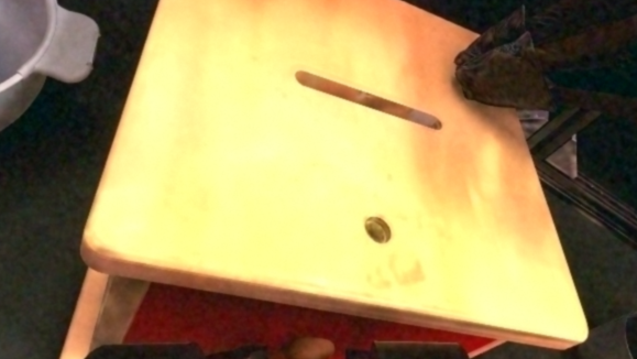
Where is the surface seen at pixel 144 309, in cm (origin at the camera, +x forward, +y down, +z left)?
(14.9, 3.7, 5.0)

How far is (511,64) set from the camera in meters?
0.179

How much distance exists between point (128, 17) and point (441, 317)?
0.841 ft

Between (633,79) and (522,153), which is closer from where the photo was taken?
(633,79)

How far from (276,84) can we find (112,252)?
7.5 cm

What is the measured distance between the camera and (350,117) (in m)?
0.167

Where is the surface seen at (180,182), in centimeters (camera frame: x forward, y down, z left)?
(12.6, 0.1, 3.4)

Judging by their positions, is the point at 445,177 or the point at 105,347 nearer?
the point at 105,347

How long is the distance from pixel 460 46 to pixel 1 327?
0.710ft

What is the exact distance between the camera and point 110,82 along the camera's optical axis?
0.884 feet

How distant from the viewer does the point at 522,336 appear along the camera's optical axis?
0.151 meters

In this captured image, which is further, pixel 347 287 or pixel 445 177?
pixel 445 177

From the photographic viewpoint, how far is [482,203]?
17.2cm

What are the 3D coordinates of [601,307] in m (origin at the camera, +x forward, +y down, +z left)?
(0.340, 0.087, -0.192)

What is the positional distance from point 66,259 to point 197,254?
12.2cm

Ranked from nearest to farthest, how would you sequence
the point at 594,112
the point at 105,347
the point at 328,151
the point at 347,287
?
the point at 105,347
the point at 347,287
the point at 328,151
the point at 594,112

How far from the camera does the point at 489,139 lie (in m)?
0.195

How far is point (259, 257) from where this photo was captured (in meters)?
0.124

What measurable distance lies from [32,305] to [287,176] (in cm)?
12.5

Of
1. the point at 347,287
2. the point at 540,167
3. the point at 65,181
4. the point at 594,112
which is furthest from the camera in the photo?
the point at 540,167

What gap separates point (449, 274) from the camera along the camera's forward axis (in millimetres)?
147

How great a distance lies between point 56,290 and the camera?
0.671 ft

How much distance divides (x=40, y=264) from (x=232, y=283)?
0.413 feet
